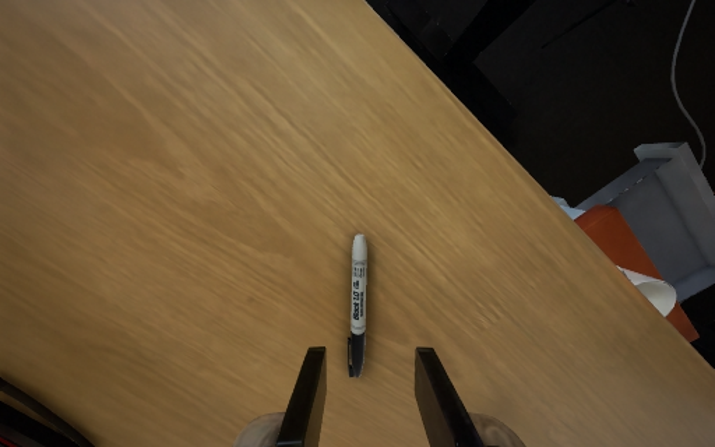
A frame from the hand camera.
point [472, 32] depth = 57.5 cm
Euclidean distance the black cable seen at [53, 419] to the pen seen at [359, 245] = 39.0 cm
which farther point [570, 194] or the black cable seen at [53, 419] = point [570, 194]
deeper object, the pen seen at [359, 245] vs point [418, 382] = the pen seen at [359, 245]
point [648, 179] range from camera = 47.4 cm
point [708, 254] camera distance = 50.5 cm
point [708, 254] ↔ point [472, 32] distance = 78.5 cm
